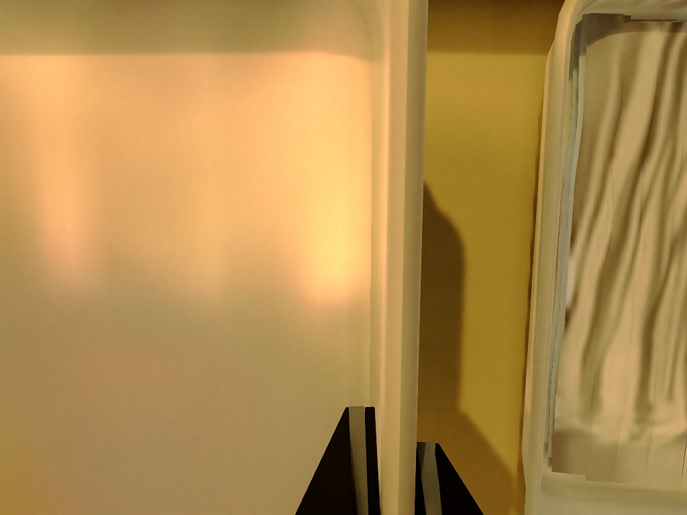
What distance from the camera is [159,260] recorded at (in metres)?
0.169

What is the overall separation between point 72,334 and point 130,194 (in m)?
0.040

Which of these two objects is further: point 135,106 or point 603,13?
point 603,13

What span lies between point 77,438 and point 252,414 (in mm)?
48

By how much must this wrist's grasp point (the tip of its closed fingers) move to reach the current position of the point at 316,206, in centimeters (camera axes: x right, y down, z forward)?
(-1.3, -5.0, 3.7)

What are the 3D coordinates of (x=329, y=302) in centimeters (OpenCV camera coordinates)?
(-0.3, 1.0, 16.5)

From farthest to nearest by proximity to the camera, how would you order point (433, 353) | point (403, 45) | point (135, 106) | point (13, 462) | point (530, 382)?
point (433, 353) → point (530, 382) → point (13, 462) → point (135, 106) → point (403, 45)

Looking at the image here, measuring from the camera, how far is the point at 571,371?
280 mm

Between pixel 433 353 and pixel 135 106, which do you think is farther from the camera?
pixel 433 353

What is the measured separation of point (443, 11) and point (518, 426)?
7.10 inches

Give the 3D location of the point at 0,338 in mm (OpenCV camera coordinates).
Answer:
(-88, 21, 180)

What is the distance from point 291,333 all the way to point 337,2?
0.249 ft

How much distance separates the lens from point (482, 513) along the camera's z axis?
101 mm

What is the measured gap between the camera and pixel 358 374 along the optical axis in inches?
6.58

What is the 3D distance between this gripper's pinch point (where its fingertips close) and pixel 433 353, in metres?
0.188

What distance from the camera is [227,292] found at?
168mm

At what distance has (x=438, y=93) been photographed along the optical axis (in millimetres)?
289

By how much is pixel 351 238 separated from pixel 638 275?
156 millimetres

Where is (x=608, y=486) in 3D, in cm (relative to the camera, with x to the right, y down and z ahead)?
(11.6, 10.0, 30.8)

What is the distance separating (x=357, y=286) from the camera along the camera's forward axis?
163 mm

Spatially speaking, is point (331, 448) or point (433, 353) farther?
point (433, 353)

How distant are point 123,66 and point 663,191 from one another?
0.656 ft

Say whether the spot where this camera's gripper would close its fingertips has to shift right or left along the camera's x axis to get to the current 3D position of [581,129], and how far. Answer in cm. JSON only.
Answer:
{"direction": "right", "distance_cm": 8.3}

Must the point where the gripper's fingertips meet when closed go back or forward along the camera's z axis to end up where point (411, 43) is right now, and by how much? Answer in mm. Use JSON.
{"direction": "back", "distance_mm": 42}

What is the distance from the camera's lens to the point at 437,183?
29.5 cm

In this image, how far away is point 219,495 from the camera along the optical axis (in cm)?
18.1

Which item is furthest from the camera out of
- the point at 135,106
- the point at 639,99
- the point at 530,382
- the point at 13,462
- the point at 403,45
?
the point at 530,382
